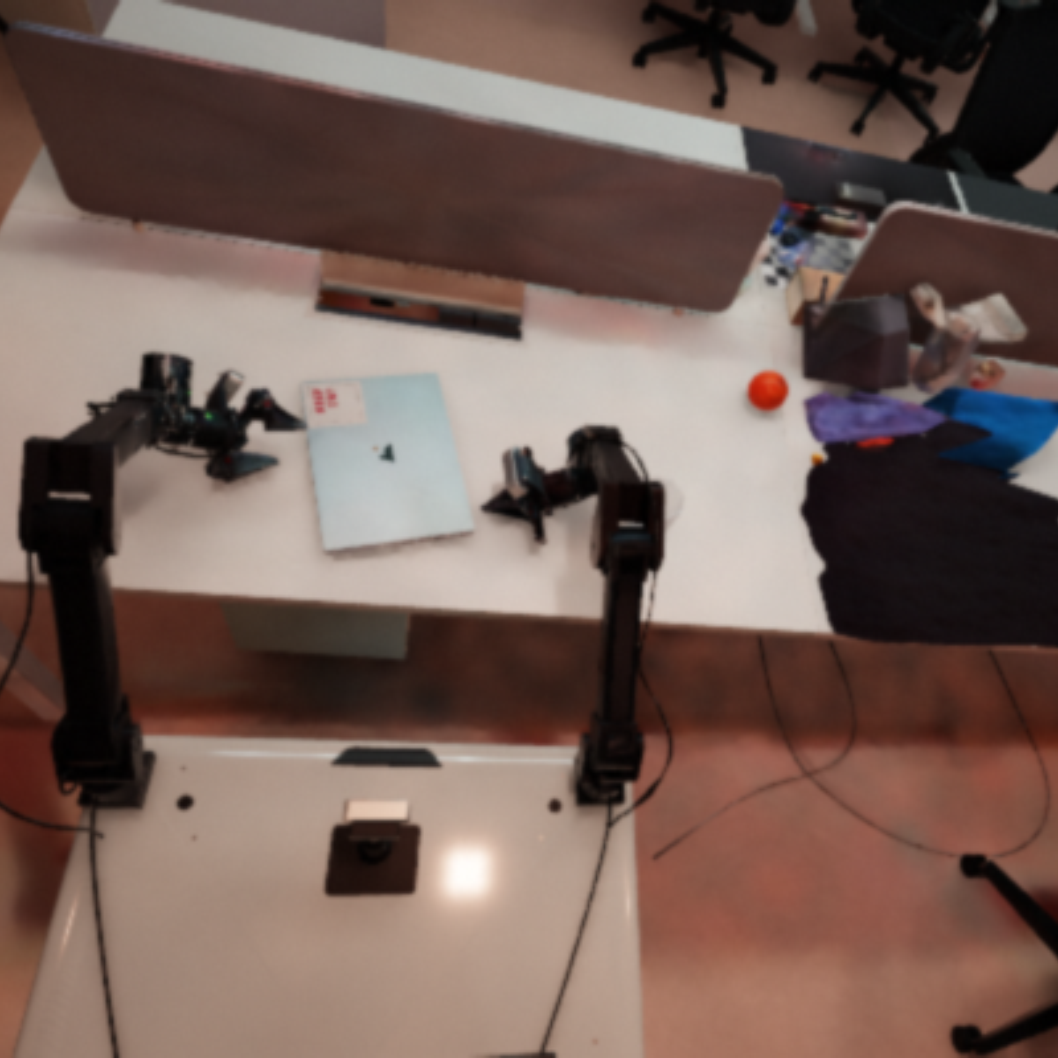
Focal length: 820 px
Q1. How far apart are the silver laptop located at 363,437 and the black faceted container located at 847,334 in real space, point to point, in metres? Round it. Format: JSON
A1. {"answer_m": 0.9}

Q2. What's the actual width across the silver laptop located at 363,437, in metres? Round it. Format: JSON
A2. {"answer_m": 0.2}

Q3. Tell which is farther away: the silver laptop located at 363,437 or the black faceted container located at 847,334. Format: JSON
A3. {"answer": "black faceted container"}

